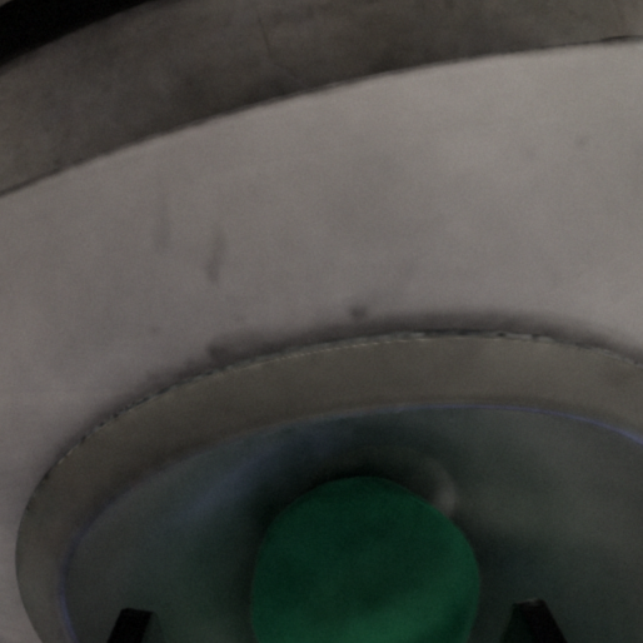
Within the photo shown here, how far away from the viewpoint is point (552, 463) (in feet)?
0.385

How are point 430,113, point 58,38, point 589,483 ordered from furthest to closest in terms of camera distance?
point 58,38
point 589,483
point 430,113

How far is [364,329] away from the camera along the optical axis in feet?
0.202

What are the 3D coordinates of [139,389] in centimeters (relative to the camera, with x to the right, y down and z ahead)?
(-2.6, 1.0, 6.6)

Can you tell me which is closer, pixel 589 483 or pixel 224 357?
pixel 224 357

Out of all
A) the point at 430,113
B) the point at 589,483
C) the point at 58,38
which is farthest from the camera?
the point at 58,38

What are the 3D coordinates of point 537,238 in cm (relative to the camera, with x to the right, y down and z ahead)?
(2.7, -1.0, 5.7)

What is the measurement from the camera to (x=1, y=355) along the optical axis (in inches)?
2.58

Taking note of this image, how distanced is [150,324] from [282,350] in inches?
0.71

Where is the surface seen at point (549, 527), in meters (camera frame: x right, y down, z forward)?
(0.067, 0.063, 0.127)

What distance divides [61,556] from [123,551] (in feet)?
0.106

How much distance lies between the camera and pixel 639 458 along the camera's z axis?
0.084 metres

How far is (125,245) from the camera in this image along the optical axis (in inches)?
2.33

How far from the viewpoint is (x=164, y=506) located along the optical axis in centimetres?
11.3

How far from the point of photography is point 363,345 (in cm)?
5.9

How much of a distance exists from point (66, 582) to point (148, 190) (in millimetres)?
78

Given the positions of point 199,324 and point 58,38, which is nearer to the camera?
point 199,324

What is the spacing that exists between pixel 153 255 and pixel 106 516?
0.196 feet

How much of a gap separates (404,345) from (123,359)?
0.038 meters

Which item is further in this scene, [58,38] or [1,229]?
[58,38]

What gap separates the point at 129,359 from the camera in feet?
0.211

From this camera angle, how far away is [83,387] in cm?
6.6
